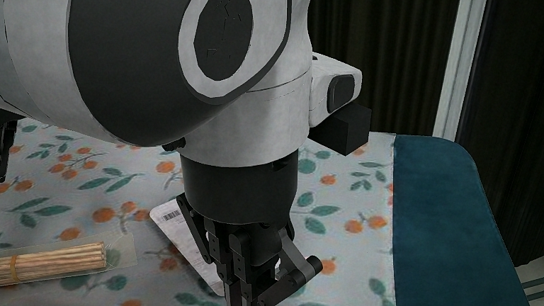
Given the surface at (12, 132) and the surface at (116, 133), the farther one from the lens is the surface at (12, 132).
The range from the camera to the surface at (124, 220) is 64.2 centimetres.
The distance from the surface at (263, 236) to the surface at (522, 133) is 88.2 centimetres.
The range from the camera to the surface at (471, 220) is 64.4 centimetres.
